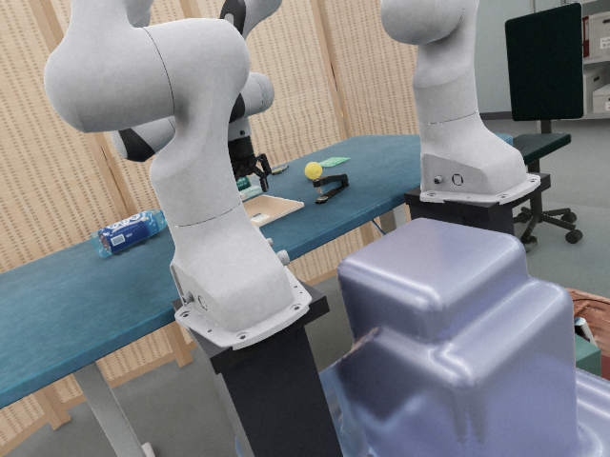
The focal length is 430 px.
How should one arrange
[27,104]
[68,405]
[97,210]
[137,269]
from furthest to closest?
[68,405] > [97,210] > [27,104] > [137,269]

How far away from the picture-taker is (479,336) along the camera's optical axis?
20.84 inches

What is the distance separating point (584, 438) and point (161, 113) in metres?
0.809

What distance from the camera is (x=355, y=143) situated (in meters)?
1.612

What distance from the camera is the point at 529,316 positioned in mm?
548

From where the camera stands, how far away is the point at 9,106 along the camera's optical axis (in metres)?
1.364

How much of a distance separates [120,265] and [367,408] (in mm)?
637

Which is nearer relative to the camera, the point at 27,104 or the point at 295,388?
the point at 295,388

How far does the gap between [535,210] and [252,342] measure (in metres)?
1.883

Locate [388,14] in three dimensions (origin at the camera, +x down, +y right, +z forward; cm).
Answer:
(-34.0, 13.3, 68.1)

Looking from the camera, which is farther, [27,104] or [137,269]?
[27,104]

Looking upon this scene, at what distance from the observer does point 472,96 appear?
0.767m

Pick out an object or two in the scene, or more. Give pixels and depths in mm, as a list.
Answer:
- office chair (557,59): 1801 mm
- black stapler (331,182): 1047 mm
- blue drink bottle (109,238): 1053 mm

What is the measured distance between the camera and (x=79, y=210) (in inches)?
59.56

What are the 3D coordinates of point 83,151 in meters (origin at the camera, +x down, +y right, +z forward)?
(-0.265, -0.765, 1.478)

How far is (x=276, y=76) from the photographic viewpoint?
5.776ft

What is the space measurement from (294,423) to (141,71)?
55.9cm

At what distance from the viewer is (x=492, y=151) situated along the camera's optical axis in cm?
74.7
